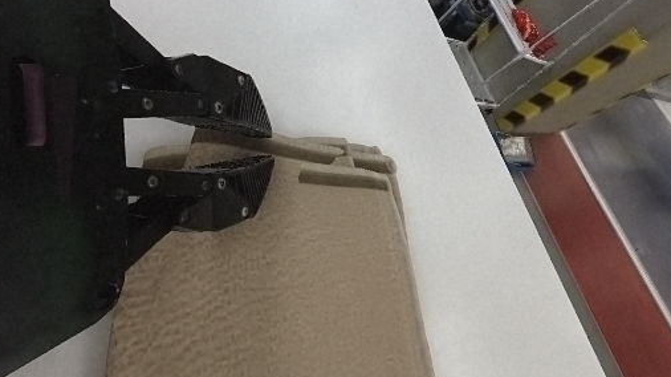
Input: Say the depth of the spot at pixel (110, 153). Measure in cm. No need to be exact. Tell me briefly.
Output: About 7 cm from the camera.
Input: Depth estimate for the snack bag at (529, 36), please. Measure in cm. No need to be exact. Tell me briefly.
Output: 147 cm or so.
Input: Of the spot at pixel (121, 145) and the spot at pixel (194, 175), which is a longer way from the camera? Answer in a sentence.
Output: The spot at pixel (194, 175), it's more distant.
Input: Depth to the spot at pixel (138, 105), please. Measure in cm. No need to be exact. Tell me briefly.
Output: 9 cm or so.
